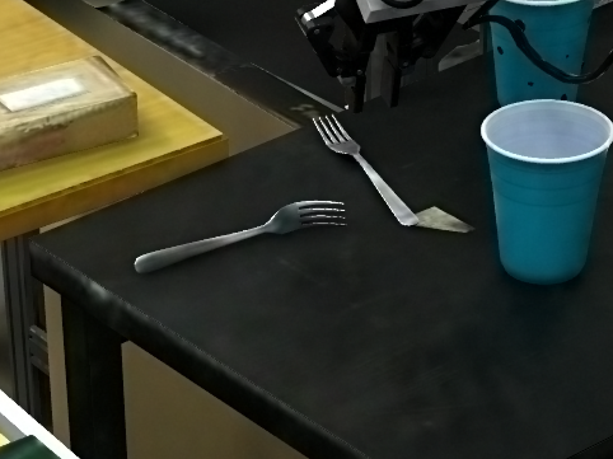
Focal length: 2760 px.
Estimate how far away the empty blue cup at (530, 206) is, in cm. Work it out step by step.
Physical size: about 13.6 cm
Opposite edges: (514, 278), (555, 100)
Size in the image = sqrt((555 - 514)^2 + (278 - 100)^2) = 183 px
Depth = focal length * physical size / size in the image = 2760 * 13.6 / 183 = 205.1 cm
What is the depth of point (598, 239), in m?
2.118
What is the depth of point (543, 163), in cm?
199.3
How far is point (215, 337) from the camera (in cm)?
203.2
